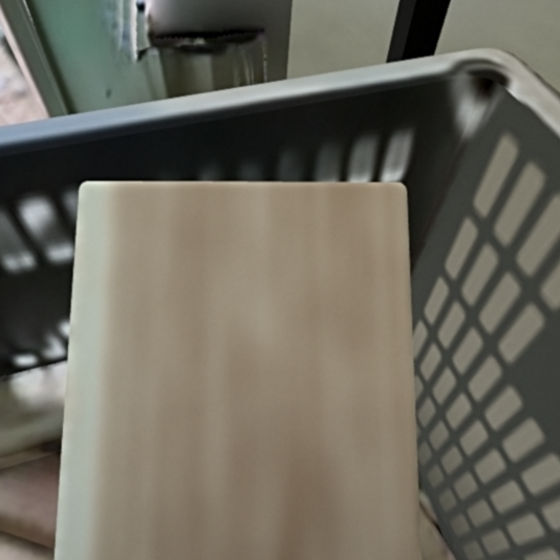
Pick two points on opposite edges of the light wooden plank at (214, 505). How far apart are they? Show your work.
Physical size ≈ 4.7 cm
Endpoints: (57, 505), (419, 505)
Apparent size = 419 - 57 = 362 px
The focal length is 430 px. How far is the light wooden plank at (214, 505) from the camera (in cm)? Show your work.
Distance = focal length × physical size / apparent size = 430 × 4.7 / 362 = 5.6 cm
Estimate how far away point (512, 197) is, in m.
0.199
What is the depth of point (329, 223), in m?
0.061
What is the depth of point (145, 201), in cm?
6.2
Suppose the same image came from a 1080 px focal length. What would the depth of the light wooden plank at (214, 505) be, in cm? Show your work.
Distance = focal length × physical size / apparent size = 1080 × 4.7 / 362 = 14.0 cm
